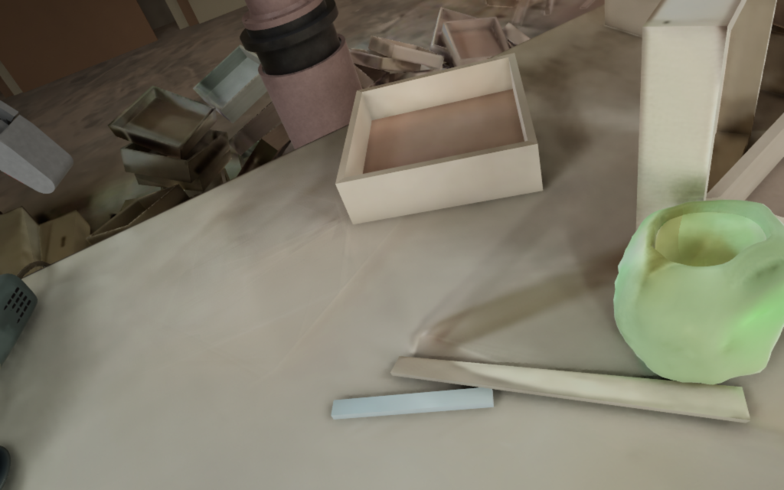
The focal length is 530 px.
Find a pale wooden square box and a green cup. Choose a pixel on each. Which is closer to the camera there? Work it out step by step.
Pale wooden square box: pixel (472, 146), depth ≈ 59.6 cm
Green cup: pixel (729, 275), depth ≈ 27.5 cm
Compare the depths: 27.5 < 59.6
Closer: green cup
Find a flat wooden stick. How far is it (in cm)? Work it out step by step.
Position in the image: (716, 406)
Edge pixels: (398, 358), (747, 405)
Size in the image = √((747 − 398)² + (405 − 358)²) = 352 px
True size ≈ 23.2 cm
Distance = focal length × true size / size in the image = 530 × 23.2 / 352 = 34.9 cm
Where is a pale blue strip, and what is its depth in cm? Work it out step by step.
Position in the image: (461, 400)
Edge pixels: (332, 409), (492, 396)
Size in the image = √((492 − 332)² + (409 − 396)²) = 161 px
True size ≈ 12.2 cm
Distance = focal length × true size / size in the image = 530 × 12.2 / 161 = 40.2 cm
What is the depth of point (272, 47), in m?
0.809
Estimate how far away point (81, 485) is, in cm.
42.8
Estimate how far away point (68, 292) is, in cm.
63.5
